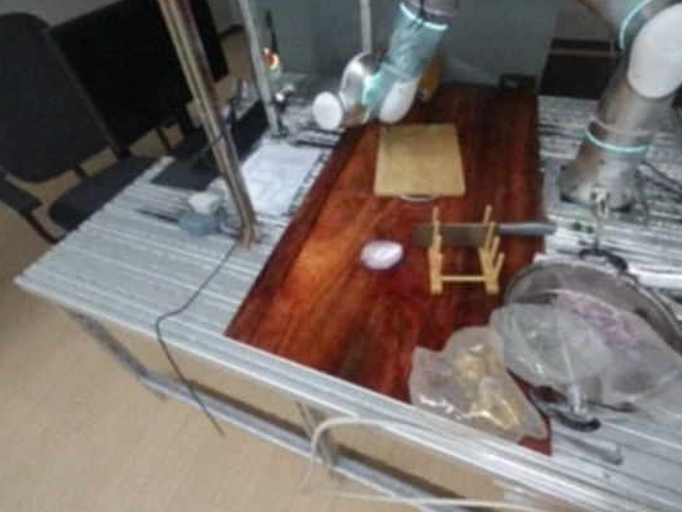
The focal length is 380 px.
Is the clear plastic bag located at 678,398 more distant from the camera than 0.76 metres?
(a) No
(b) Yes
a
Checking: how far is the purple onion located at 373,255 from the white sheet located at 271,181?
(a) 0.953 metres
(b) 2.085 metres
(c) 0.435 metres
(d) 4.562 metres
c
What is the distance between the camera and the purple onion located at 373,255?
(a) 0.472 metres
(b) 0.825 metres
b
